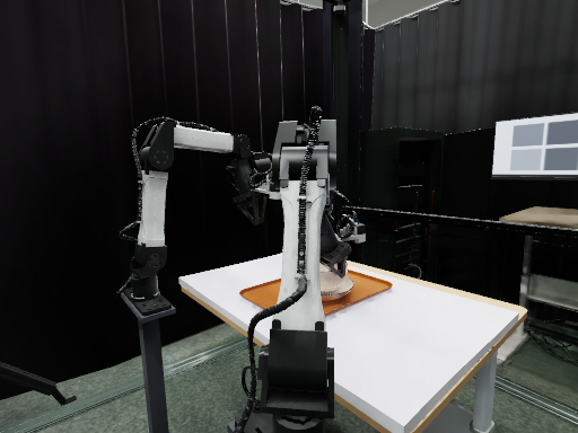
Pixel (464,329) has a depth from the camera of 2.2 feet.
Out of pixel (34,394) and pixel (256,321), the one further from the camera is pixel (34,394).
The distance from the camera to pixel (192,415) is 4.3 feet.
Relative to the camera, pixel (219,346) sits at a depth of 5.8 feet.
From the viewpoint of this photo, pixel (27,408) is 4.5 feet away.
In this image, the depth of pixel (224,386) is roughly 4.9 feet.
The straight-line distance between pixel (27,408) and pixel (219,346) is 2.8 feet.
